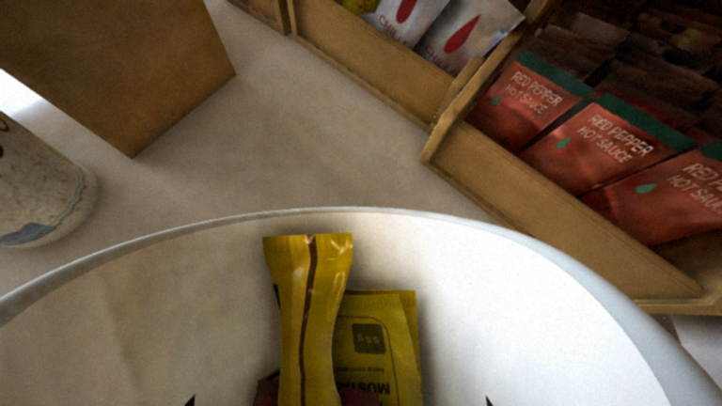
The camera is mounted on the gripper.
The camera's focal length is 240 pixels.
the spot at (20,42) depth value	10.7 cm
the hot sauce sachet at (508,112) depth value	14.3 cm
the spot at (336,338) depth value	7.7 cm
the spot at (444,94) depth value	17.0 cm
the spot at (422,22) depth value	15.6 cm
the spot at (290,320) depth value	7.0 cm
